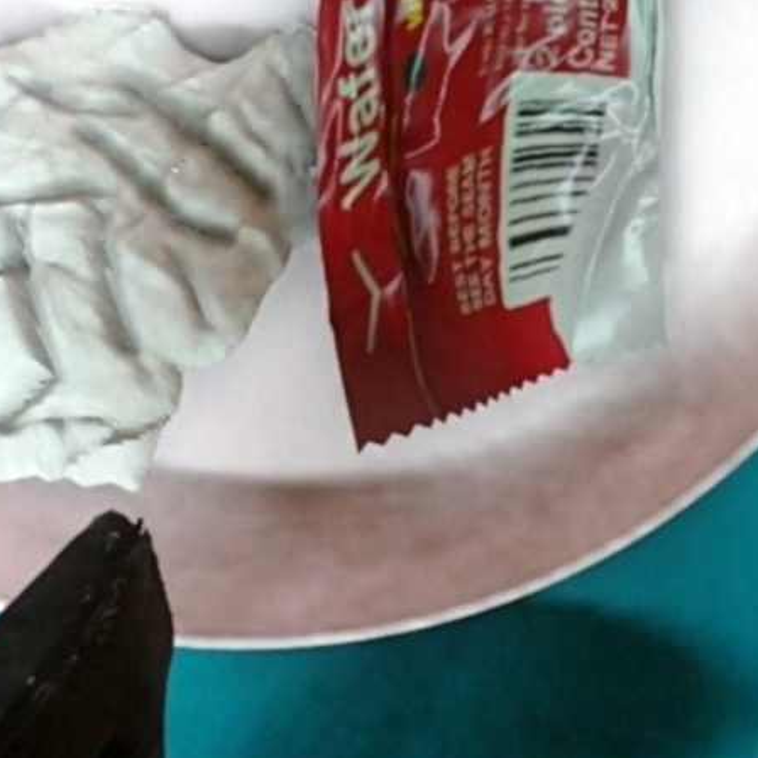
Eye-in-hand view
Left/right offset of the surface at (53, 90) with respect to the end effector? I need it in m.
left: 0.07 m
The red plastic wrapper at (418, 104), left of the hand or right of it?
left
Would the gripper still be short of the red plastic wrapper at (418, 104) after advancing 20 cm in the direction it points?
no
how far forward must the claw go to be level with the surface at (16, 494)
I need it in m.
0.07 m
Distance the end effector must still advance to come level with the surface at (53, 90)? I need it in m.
0.09 m
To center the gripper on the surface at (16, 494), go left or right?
left
